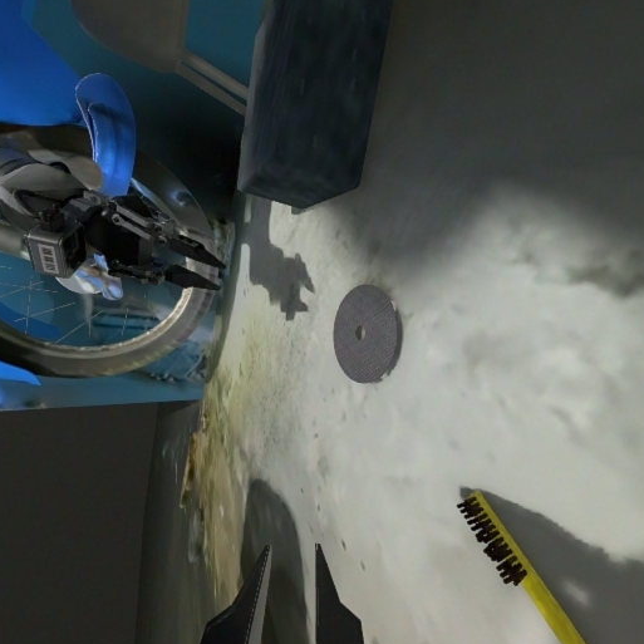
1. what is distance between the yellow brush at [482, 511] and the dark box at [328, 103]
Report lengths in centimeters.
Estimated: 38.4 cm.
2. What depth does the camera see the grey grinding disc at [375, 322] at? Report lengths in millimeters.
289 mm.
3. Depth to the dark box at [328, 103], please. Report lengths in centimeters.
Around 29.4 cm.
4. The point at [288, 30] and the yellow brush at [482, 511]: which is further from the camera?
The point at [288, 30] is the more distant one.
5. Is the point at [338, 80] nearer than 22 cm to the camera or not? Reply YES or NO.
NO
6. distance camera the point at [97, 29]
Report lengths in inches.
Roughly 18.4 in.
